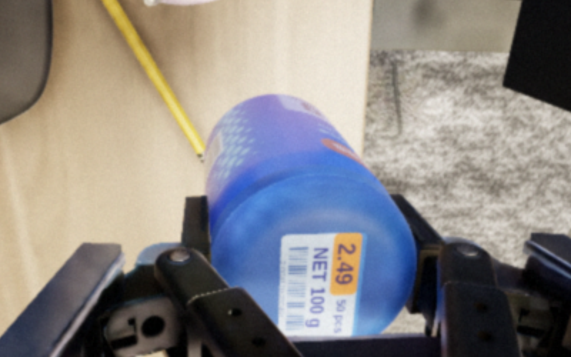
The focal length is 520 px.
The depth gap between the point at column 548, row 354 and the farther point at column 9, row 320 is 22.2 centimeters.
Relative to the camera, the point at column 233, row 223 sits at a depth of 12.7 centimeters.
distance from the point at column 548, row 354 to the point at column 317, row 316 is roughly 5.5 centimeters
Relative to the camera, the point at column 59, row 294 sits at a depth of 9.5 centimeters.
